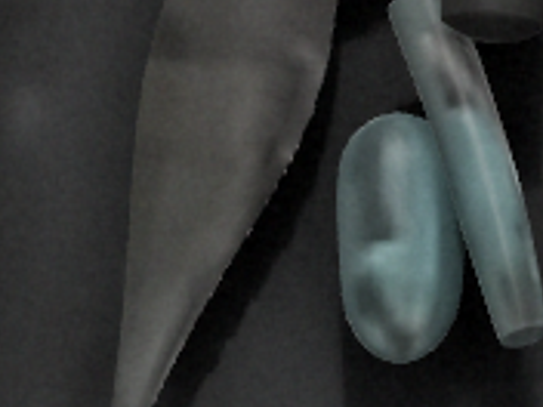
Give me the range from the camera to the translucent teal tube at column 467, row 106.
47.0 centimetres
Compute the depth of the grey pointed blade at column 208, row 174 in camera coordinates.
47.7 centimetres
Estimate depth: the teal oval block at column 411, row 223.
46.9 centimetres
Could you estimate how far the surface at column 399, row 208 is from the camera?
46.9 centimetres
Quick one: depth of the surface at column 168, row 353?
47.3 centimetres
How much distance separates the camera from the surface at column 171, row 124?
47.9 centimetres
